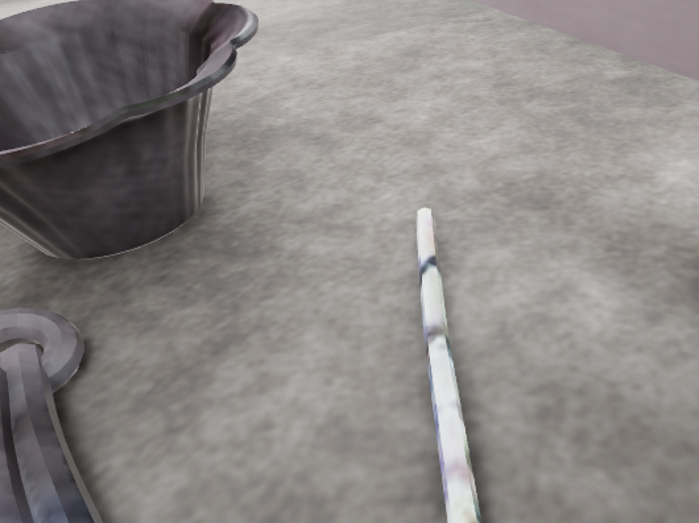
Taking depth into account, what's the distance between the thin white rod at (449,416) and the grey flower pot at (111,103)?
Straight line: 0.346 metres.
Distance of the point at (9,416) from camera < 0.12 metres? (Y/N)
N
Depth reading at the grey flower pot at (111,103)?
Its depth is about 0.448 metres.
Say how far the point at (108,223) is from the point at (33,96).
Looks like 0.135 metres.
If you stretched a string from the point at (422,219) straight to the point at (25,170), how long would it be?
roughly 0.186 metres
closest to cam between the thin white rod at (449,416) and the point at (108,223)?
The thin white rod at (449,416) is closer.
How long would a straight line from the point at (455,407) to the point at (9,416) be?
approx 0.165 metres
